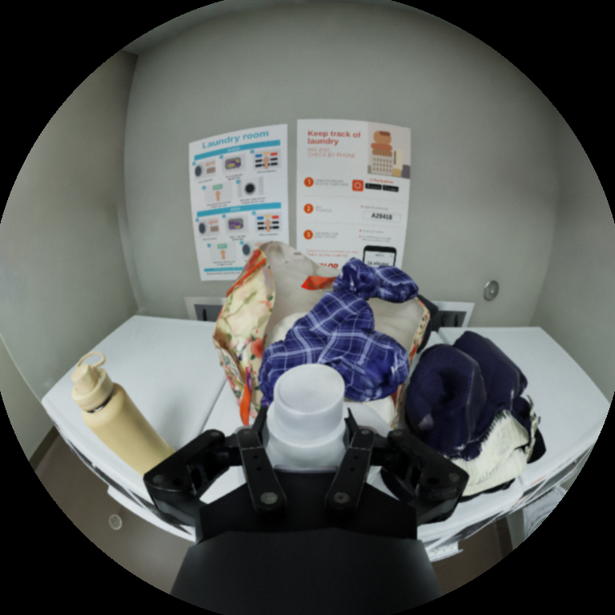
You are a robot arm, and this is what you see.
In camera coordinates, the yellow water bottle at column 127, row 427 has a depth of 20.2 centimetres.
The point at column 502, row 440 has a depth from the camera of 21.3 centimetres.
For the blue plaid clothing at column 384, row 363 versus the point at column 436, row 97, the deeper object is the point at column 436, row 97.
